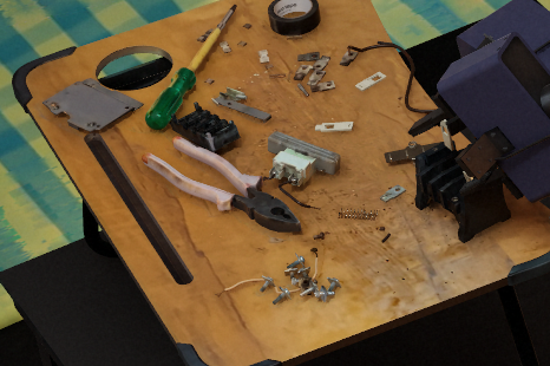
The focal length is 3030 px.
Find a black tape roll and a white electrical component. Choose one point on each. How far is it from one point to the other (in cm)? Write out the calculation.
Black tape roll: at (312, 7), depth: about 324.1 cm
White electrical component: at (294, 159), depth: about 302.5 cm
Offset in the image plane: about 17.5 cm
Depth offset = 324.1 - 302.5 = 21.6 cm
Distance = sqrt(offset in the image plane^2 + depth offset^2) = sqrt(17.5^2 + 21.6^2) = 27.8 cm
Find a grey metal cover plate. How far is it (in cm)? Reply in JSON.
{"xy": [86, 112], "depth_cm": 314.8}
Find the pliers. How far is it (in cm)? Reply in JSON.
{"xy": [247, 185], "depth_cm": 301.6}
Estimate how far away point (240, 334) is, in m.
2.867
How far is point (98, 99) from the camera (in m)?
3.164
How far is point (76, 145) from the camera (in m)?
3.118
